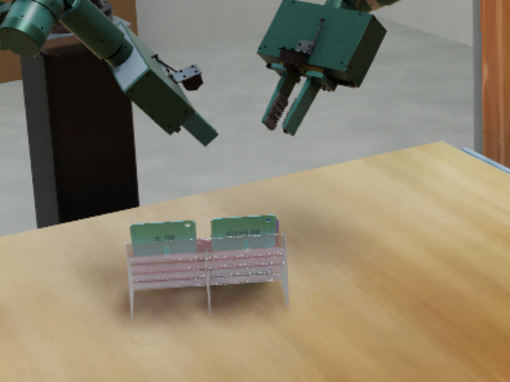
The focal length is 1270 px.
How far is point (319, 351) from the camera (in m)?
1.497
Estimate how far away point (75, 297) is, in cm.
166.8
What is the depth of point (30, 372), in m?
1.486
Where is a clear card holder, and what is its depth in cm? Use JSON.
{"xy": [174, 271], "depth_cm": 163.5}
